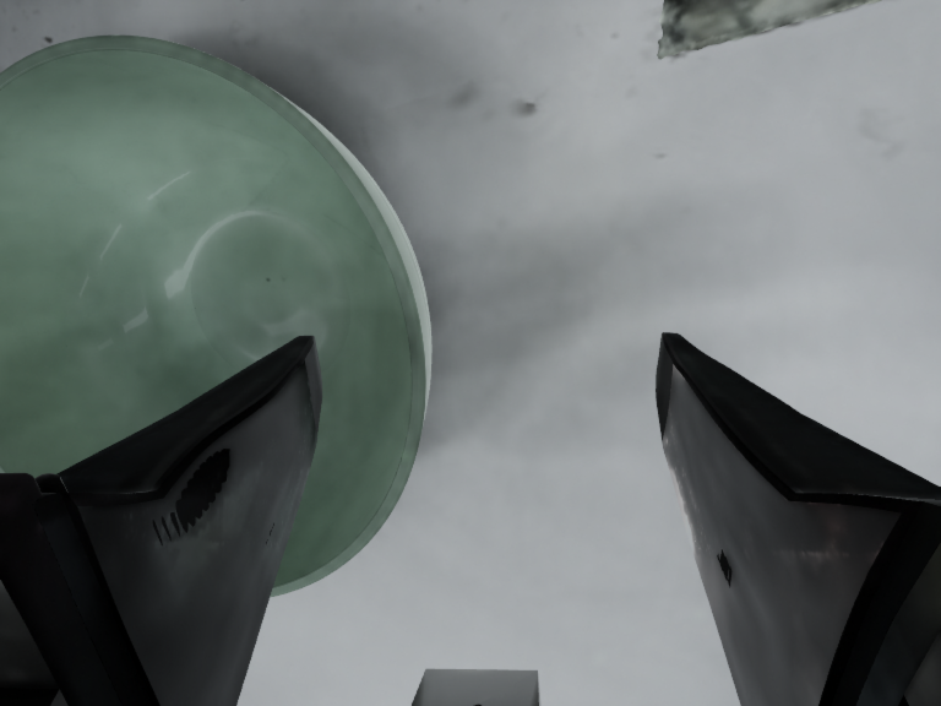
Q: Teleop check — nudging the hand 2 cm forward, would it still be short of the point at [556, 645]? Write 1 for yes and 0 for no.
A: 1
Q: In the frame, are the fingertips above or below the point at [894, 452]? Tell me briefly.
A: In the frame, the fingertips are above the point at [894, 452].
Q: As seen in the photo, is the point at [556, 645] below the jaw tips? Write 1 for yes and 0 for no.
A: 1.
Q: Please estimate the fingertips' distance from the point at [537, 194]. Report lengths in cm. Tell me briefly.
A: The point at [537, 194] is 7.0 cm away.
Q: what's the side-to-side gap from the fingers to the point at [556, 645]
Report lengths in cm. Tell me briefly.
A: It's 2.3 cm right.
